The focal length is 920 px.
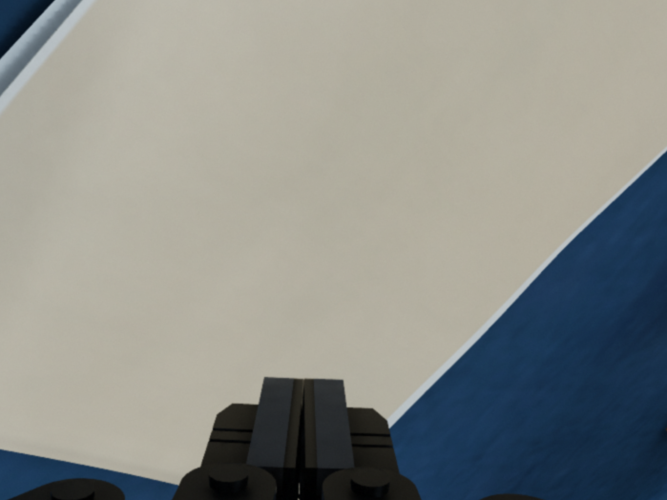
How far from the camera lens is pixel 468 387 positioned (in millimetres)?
390

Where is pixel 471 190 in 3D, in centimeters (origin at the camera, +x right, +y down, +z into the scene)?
(4.3, -1.8, 28.6)

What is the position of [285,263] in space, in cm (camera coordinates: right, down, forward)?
(-1.4, 0.4, 26.1)

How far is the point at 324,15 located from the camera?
20.9 cm

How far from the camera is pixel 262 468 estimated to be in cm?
12.2

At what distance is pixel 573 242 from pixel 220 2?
0.672ft

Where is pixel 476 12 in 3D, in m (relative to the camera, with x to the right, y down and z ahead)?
(0.036, -0.060, 0.235)

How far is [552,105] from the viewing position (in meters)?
0.28

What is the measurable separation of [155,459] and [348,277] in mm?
84

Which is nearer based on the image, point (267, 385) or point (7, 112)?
point (267, 385)

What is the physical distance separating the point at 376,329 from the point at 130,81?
14.5cm

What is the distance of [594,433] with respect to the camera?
0.52 m

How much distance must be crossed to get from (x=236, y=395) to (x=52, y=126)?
129mm

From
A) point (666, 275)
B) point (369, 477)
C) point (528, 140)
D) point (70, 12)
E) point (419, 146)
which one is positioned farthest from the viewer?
point (666, 275)

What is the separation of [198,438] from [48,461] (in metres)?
0.05

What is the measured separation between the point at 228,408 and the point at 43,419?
0.375 ft

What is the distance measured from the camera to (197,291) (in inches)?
9.73

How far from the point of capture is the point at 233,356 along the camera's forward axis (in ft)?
0.91

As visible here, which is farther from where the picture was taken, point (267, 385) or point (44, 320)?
point (44, 320)

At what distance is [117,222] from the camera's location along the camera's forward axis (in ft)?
0.70

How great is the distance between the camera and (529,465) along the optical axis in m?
0.49

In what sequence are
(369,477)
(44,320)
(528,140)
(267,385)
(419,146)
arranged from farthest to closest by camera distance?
(528,140), (419,146), (44,320), (267,385), (369,477)

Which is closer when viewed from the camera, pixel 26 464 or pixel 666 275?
pixel 26 464
